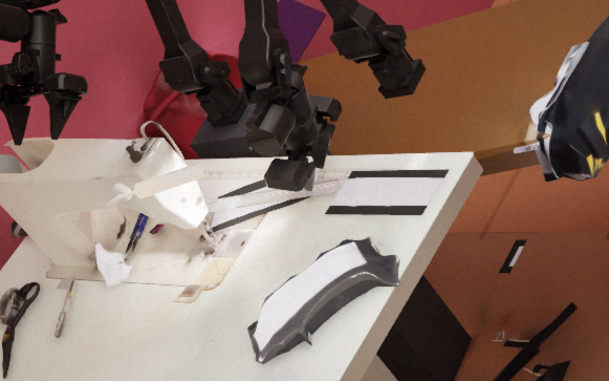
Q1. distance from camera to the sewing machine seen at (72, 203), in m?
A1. Looks like 2.74 m.

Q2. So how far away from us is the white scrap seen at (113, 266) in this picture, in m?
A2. The white scrap seen at (113, 266) sits about 2.83 m away.

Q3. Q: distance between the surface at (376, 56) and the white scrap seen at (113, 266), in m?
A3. Estimated: 0.58 m.

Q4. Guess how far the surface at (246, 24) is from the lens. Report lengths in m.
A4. It's 2.49 m away.

